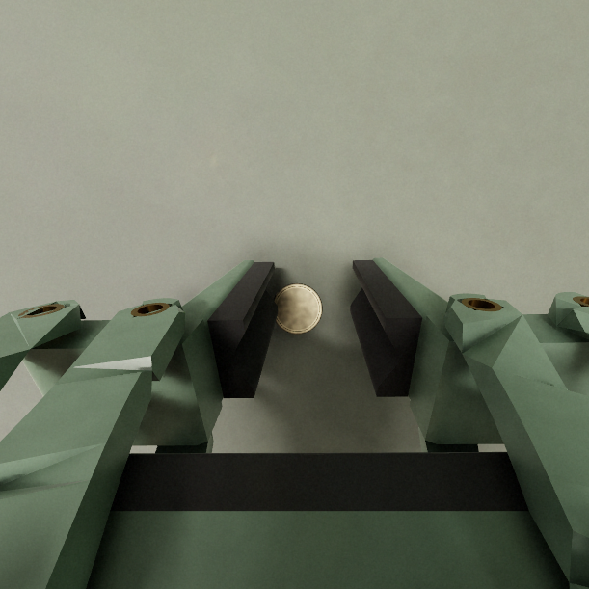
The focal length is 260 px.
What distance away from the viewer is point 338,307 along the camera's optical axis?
4.56 inches

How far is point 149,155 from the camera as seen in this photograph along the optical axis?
0.121m

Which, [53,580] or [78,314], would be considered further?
[78,314]

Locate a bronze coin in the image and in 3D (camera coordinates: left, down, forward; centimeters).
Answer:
(302,319), at (-0.4, 1.2, 11.5)

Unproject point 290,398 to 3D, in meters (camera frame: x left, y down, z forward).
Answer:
(0.001, 0.049, 0.118)

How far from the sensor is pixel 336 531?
1.8 cm

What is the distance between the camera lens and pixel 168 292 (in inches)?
4.78

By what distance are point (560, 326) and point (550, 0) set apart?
0.149 metres

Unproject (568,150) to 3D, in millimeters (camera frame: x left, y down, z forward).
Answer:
(-115, -59, 108)

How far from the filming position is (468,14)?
0.110 m

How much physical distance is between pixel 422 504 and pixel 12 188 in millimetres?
181

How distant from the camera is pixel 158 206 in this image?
0.397 ft

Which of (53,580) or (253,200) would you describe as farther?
(253,200)

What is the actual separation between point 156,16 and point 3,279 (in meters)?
0.130

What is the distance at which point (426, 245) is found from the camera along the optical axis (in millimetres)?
113

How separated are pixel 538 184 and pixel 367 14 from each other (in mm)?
99

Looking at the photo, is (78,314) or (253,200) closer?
(78,314)

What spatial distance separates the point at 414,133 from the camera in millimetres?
112
